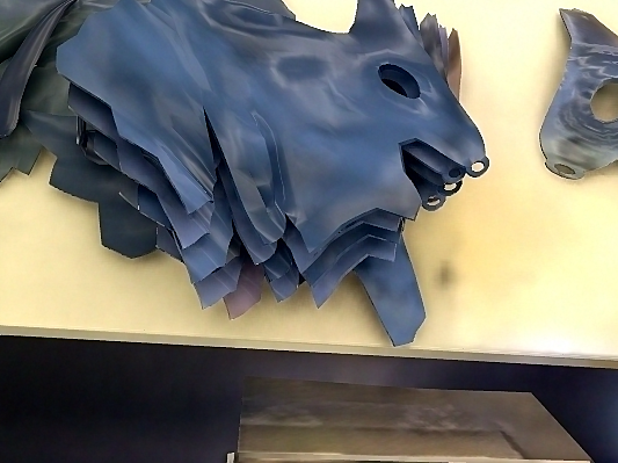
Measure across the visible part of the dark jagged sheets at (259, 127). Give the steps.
Actual size ≈ 14.9 cm
Endpoints: (115, 127), (477, 127)
Apparent size = 477 − 115 = 362 px
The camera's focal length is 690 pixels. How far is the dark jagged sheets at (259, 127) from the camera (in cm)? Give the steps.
Distance from the camera = focal length × actual size ÷ apparent size = 690 × 14.9 ÷ 362 = 28.4 cm
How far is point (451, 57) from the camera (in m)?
0.370
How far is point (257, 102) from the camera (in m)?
0.300
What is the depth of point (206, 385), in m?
1.020
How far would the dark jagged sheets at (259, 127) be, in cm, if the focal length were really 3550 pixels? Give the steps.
Distance from the camera = focal length × actual size ÷ apparent size = 3550 × 14.9 ÷ 362 = 146.1 cm
